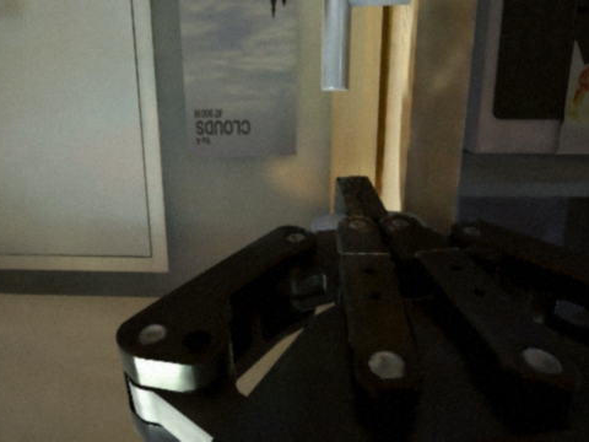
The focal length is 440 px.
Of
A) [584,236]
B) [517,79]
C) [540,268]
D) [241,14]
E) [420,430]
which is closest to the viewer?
[420,430]

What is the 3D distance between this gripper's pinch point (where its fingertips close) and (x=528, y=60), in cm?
49.1

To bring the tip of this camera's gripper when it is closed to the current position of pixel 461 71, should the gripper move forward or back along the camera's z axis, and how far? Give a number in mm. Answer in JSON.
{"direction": "back", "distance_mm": 37}

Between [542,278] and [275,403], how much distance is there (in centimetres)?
7.4

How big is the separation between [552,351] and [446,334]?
18mm

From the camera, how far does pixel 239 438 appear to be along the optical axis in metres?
0.068

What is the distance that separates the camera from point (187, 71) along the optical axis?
118.0cm

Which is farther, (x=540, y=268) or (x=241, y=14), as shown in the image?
(x=241, y=14)

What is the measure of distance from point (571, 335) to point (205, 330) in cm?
9.2

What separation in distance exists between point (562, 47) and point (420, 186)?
20.42 inches

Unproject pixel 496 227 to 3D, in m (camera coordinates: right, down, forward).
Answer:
(0.055, 0.002, 0.123)

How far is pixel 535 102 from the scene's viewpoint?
551mm

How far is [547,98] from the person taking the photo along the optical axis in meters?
0.549

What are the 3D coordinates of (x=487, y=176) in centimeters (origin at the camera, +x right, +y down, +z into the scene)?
(28.8, -6.7, 66.6)

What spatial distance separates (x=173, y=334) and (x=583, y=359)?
7.7 cm

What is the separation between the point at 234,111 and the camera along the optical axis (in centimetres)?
120.0

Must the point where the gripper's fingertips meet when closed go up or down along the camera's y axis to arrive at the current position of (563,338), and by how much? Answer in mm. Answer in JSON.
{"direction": "down", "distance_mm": 31}

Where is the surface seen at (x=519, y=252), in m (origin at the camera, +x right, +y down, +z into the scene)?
(0.056, 0.008, 0.111)

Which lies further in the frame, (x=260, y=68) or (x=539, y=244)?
(x=260, y=68)

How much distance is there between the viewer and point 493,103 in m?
0.558

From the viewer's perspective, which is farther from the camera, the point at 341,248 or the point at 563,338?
the point at 341,248

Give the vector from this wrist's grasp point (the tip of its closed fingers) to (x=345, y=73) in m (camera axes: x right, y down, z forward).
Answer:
(0.000, -0.053, 0.010)

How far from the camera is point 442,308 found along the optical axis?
3.76 inches

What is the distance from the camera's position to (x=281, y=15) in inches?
44.87

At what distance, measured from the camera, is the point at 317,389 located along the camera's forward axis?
7.6cm

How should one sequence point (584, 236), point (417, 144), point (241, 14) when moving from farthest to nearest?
point (241, 14) > point (584, 236) > point (417, 144)
